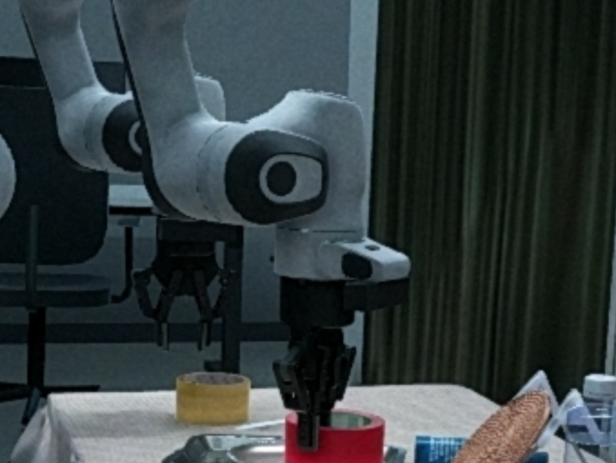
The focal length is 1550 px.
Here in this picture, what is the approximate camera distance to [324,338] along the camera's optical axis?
153.3 centimetres

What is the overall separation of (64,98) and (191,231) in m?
0.23

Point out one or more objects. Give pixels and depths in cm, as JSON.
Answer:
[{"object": "brown woven round mat", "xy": [491, 456], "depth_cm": 161.9}, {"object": "clear tape roll", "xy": [193, 407], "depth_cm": 196.2}, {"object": "red tape roll", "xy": [360, 436], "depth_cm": 154.4}, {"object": "stand", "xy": [573, 402], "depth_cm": 156.8}]

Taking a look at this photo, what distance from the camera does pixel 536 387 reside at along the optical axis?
5.616ft

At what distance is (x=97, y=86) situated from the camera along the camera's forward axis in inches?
77.89

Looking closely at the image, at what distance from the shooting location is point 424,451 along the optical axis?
1.74 metres

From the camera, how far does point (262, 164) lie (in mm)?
1420

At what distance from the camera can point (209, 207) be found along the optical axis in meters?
1.46

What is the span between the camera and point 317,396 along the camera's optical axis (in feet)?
5.01

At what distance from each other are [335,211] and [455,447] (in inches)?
15.32

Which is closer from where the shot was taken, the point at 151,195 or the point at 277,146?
the point at 277,146

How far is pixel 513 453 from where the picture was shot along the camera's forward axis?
1.58 metres

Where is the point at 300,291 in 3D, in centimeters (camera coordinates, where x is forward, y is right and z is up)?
(150.4, -0.7, -5.8)

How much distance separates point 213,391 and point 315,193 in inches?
22.29

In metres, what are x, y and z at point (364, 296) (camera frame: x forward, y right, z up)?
(1.462, 0.053, -0.062)

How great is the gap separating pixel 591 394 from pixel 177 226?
66.6 cm
